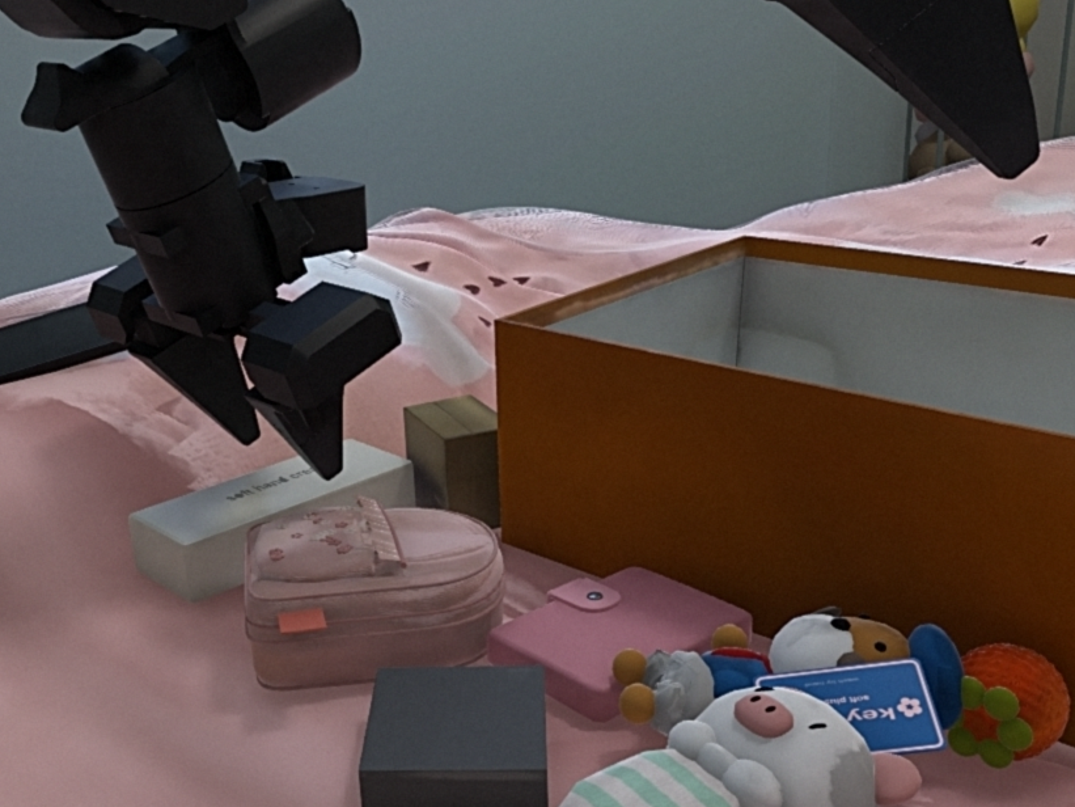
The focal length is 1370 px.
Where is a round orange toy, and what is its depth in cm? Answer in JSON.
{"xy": [1001, 675], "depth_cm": 46.8}
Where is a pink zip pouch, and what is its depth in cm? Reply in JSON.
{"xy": [355, 620], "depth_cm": 55.0}
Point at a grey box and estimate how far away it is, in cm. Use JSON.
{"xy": [487, 710], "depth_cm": 50.1}
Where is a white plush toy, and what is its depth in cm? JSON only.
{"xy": [800, 767], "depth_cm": 41.1}
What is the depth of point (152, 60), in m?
0.569
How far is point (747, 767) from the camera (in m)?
0.413
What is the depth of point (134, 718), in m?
0.555
